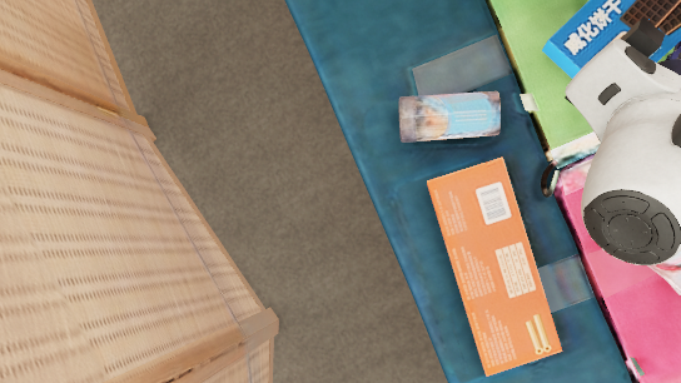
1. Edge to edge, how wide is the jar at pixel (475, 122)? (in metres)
0.049 m
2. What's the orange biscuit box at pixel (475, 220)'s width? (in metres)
0.089 m
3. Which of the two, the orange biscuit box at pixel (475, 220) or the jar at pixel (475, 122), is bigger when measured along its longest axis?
the orange biscuit box
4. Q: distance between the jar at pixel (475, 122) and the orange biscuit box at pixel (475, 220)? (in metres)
0.112 m
